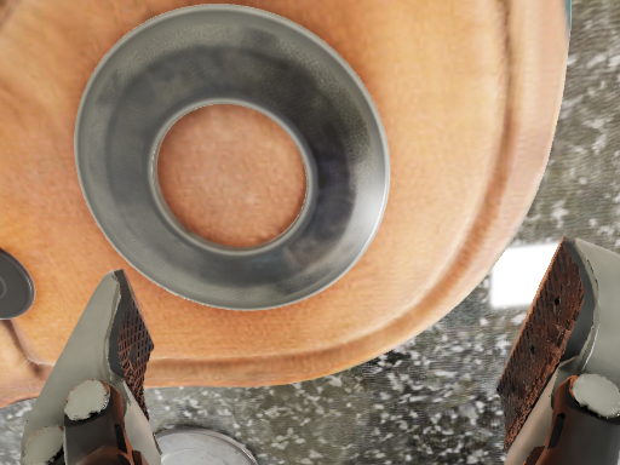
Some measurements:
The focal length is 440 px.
Input: Can you tell how far the large burner ring at column 348, row 216 is from the camera in inches?
Output: 7.6
Input: Check whether the distance from the camera to the spot at column 412, row 154 is below 4 in.
Output: No.
Input: How far is the spot at column 82, row 156 from me, looking through this camera in inches?
Output: 7.4
Input: From the camera, how far is the spot at column 515, row 7 in inches?
Output: 6.3
